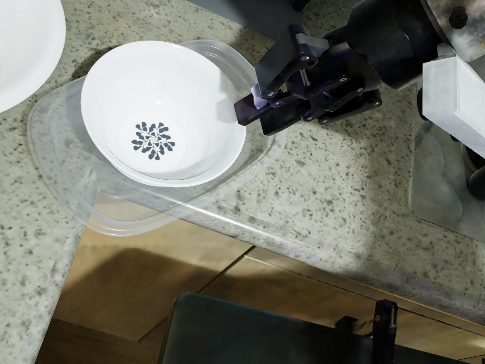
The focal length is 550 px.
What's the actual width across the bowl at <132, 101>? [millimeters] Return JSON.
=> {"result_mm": 146}
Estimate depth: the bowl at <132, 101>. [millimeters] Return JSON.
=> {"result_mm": 528}
